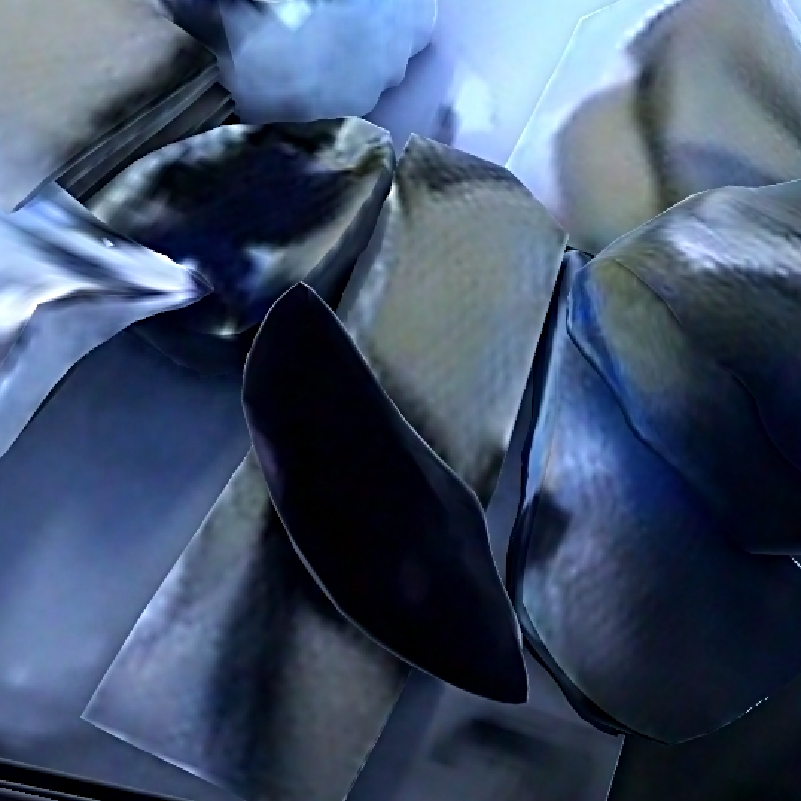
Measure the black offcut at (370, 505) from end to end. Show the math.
True size: about 13.1 cm
Endpoints: (250, 350), (524, 703)
Size in pixels = sqrt((524 - 250)^2 + (703 - 350)^2) = 447 px
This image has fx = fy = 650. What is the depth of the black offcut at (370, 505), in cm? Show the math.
Distance = focal length * true size / size in pixels = 650 * 13.1 / 447 = 19.0 cm
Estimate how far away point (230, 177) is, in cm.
20.8
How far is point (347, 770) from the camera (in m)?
0.194
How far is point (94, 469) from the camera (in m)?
0.227
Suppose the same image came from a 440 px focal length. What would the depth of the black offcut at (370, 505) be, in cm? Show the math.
Distance = focal length * true size / size in pixels = 440 * 13.1 / 447 = 12.9 cm
